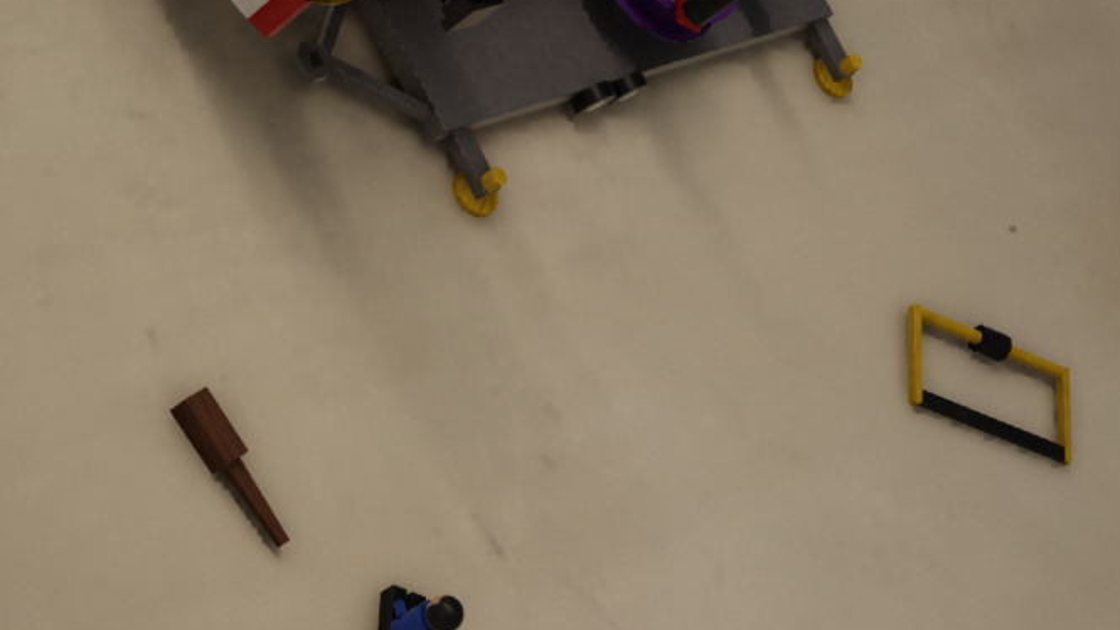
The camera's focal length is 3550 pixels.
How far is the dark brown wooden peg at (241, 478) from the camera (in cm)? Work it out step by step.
Real span ~ 7.2 cm
Opposite edges: (187, 397), (284, 543)
Apparent span = sqrt((284 - 187)**2 + (543 - 397)**2) = 175 px
Distance from the camera = focal length * real span / apparent span = 3550 * 7.2 / 175 = 146.1 cm
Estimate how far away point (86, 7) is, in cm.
152.9
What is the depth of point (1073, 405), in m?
1.861
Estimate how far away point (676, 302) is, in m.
1.694
